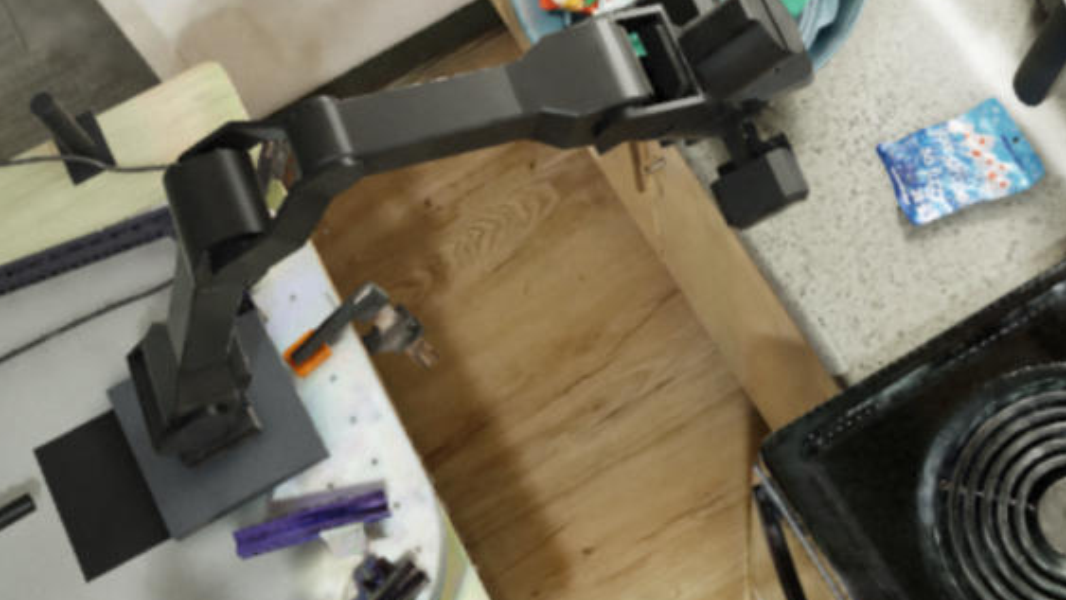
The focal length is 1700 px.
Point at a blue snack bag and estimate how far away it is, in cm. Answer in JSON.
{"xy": [934, 184], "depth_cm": 139.2}
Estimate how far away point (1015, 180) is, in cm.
138.0
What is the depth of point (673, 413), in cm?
224.2
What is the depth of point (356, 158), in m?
1.011
